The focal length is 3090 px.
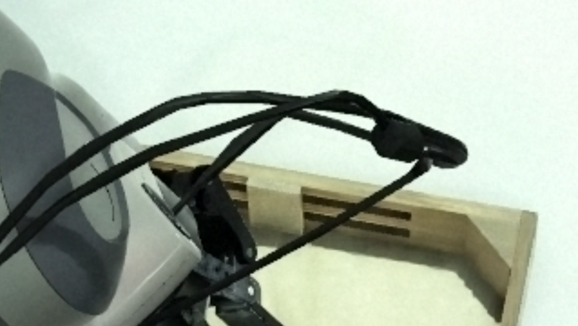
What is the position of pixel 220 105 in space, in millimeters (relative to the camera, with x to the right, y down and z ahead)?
(-39, -32, 1755)

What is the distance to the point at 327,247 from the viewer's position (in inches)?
67.24

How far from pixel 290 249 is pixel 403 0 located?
45.8 centimetres

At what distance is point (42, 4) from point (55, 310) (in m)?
0.556

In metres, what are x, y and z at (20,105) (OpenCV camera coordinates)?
(-0.111, -0.024, 1.279)

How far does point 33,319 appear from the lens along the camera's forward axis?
125.8 centimetres

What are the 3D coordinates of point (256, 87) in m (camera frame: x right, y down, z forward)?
(-0.019, -0.043, 1.760)

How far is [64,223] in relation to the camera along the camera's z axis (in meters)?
1.250

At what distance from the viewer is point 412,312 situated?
1.688 m

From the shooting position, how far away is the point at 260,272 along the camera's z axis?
1701 millimetres

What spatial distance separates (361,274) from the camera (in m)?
1.699

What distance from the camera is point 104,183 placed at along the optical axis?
1229 mm

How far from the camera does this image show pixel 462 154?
128.9 cm

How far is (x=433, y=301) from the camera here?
5.546 feet
